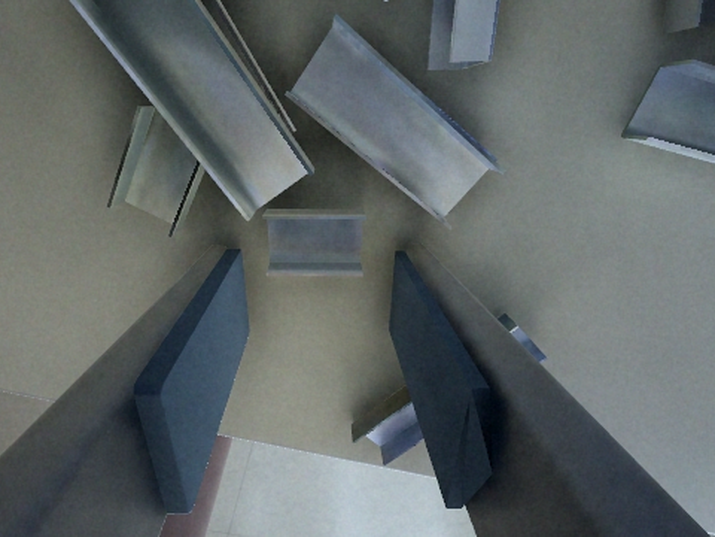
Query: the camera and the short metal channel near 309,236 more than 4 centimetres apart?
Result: yes
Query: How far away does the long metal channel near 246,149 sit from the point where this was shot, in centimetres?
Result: ~5.4 centimetres
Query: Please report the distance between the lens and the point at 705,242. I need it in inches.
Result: ~3.3 inches
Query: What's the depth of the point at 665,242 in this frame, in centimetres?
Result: ~8.4 centimetres
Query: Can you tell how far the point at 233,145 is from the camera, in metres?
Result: ~0.054 metres
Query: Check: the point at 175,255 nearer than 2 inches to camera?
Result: no
